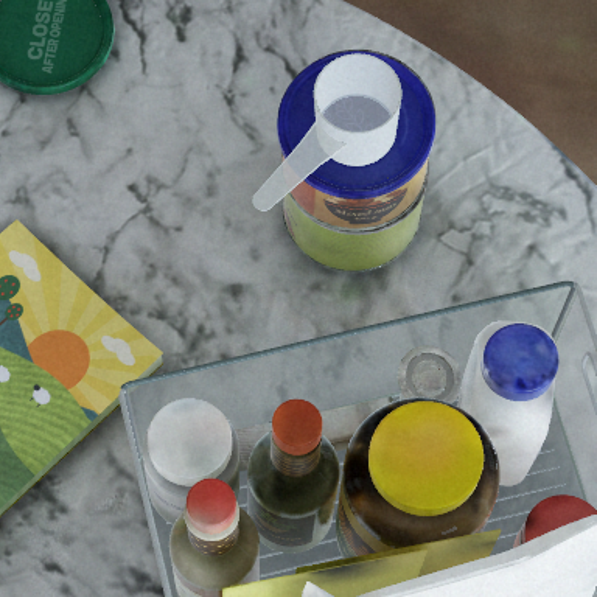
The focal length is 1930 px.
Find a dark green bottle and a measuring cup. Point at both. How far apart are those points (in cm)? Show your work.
Dark green bottle: pixel (300, 490), depth ≈ 99.5 cm
Measuring cup: pixel (341, 92), depth ≈ 106.1 cm
Difference in the image plane ≈ 21.4 cm
Depth difference = 106.1 - 99.5 = 6.6 cm
Distance = √(difference in the image plane² + depth difference²) = √(21.4² + 6.6²) = 22.4 cm
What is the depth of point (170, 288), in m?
1.165
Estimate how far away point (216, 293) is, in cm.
116.3
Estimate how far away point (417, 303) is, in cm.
115.7
